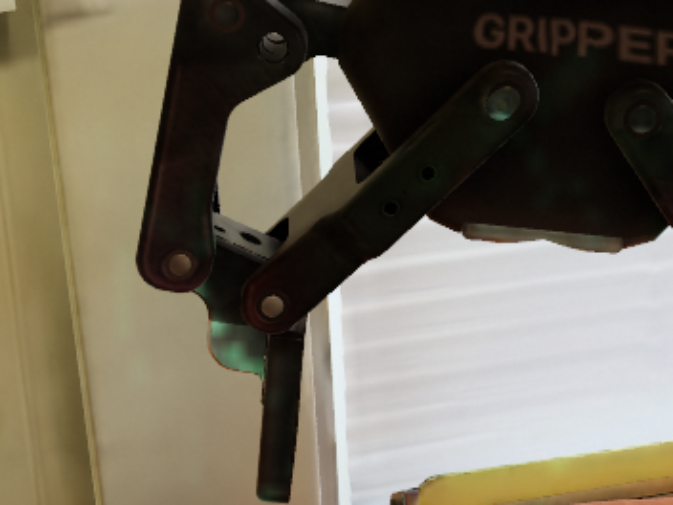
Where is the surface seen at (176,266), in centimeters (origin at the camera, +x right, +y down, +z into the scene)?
(-3.0, 0.3, 28.5)

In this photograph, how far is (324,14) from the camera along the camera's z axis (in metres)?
0.28

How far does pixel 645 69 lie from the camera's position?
0.902 feet

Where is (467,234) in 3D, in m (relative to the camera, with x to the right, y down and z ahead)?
(0.025, -0.003, 0.286)

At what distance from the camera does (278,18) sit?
0.27m

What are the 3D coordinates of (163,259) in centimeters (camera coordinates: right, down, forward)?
(-3.2, 0.1, 28.4)

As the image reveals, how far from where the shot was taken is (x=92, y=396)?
2.386ft

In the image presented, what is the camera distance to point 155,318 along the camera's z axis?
727 mm

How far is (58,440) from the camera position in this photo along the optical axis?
0.75 meters

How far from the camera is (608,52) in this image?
274 mm

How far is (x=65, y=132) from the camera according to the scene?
688mm

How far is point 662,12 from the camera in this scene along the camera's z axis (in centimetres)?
27.2
